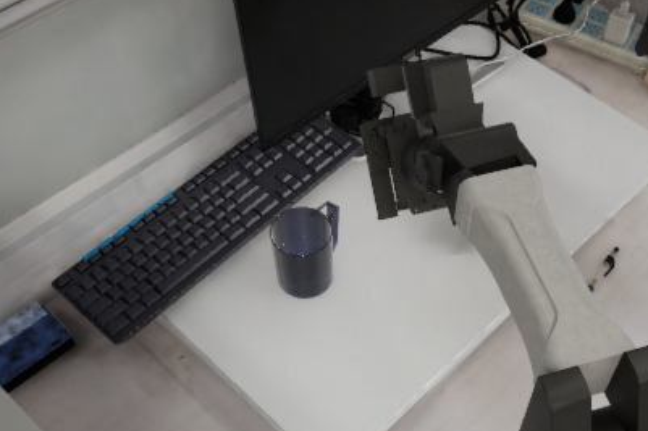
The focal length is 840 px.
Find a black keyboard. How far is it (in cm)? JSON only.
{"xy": [130, 292], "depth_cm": 103.9}
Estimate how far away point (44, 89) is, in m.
0.914
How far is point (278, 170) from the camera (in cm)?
115.8
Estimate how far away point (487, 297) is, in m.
1.078
